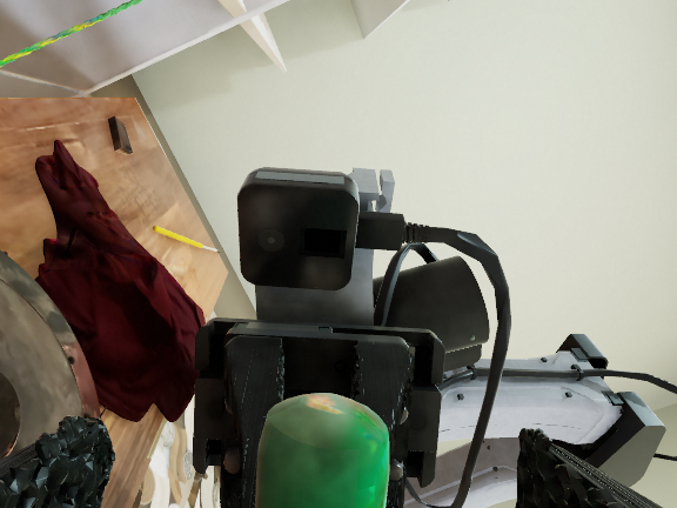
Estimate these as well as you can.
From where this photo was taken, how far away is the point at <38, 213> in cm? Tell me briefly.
Around 36.0 cm.
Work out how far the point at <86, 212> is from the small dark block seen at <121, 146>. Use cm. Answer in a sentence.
That's roughly 15.4 cm.
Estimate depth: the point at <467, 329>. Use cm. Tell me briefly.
Estimated at 24.5 cm.
